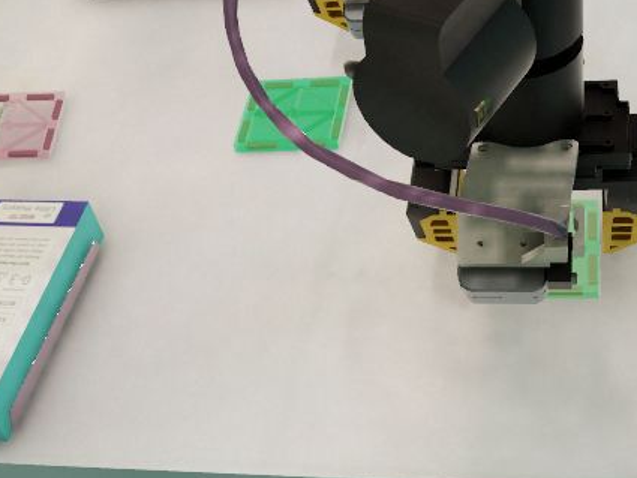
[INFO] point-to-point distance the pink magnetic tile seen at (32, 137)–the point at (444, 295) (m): 0.35
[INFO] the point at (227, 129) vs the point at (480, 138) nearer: point at (480, 138)
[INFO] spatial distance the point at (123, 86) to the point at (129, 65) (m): 0.03
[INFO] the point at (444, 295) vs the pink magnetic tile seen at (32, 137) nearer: point at (444, 295)
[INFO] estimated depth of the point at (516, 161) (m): 0.52
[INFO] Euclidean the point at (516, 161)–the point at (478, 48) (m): 0.10
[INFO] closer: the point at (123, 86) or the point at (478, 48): point at (478, 48)
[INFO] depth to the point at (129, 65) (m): 0.85
